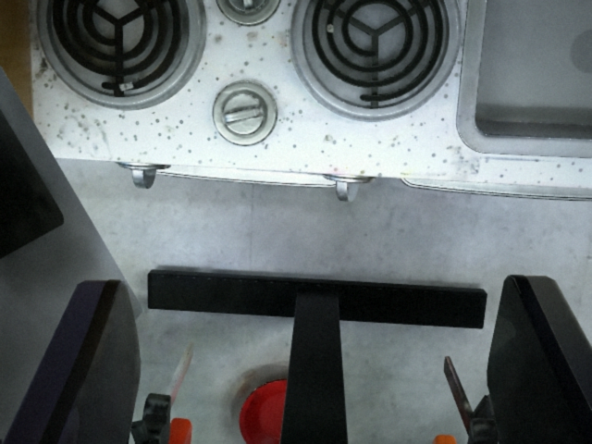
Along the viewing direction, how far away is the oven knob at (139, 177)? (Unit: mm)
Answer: 556 mm
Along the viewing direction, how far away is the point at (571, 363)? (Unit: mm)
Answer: 72 mm
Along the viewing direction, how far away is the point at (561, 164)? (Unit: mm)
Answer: 504 mm
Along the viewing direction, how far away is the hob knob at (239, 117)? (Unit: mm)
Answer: 485 mm
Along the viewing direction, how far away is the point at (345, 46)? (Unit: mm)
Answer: 484 mm
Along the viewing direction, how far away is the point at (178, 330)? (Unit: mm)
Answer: 1166 mm
